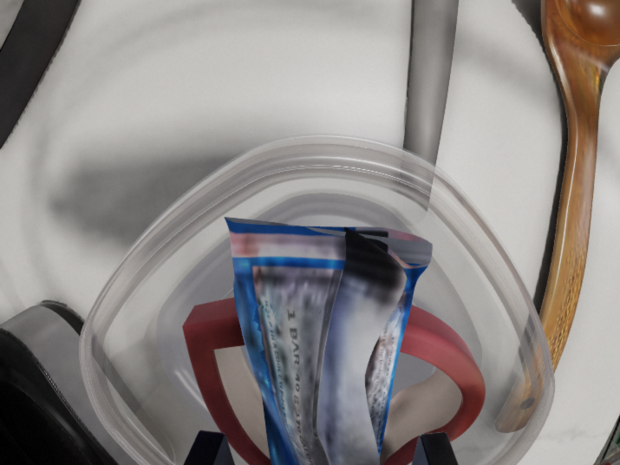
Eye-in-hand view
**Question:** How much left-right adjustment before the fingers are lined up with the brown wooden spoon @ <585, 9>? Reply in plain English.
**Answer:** Close to 13.0cm right.

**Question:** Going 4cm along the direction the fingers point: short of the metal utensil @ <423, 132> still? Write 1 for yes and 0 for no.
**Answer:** 1

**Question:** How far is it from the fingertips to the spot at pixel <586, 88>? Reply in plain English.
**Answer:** 18.3cm from the fingertips.

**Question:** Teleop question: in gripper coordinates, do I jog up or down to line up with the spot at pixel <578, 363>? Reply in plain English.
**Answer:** To aim directly at the spot at pixel <578, 363>, the end effector must shift, in its own frame, down.

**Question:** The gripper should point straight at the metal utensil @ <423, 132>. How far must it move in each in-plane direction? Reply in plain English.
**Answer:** Roughly 3.8cm right and 8.8cm up.

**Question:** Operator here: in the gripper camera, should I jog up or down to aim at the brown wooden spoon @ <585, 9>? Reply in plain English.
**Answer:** Up.

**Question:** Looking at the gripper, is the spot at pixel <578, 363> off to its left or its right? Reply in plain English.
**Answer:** Right, judging by the image.

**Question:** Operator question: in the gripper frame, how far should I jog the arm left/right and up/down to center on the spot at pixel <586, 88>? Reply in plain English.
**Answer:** It's 12.4cm right and 12.1cm up in the gripper's frame.

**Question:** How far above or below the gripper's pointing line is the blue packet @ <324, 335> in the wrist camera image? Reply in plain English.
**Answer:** Move 3.5cm up.

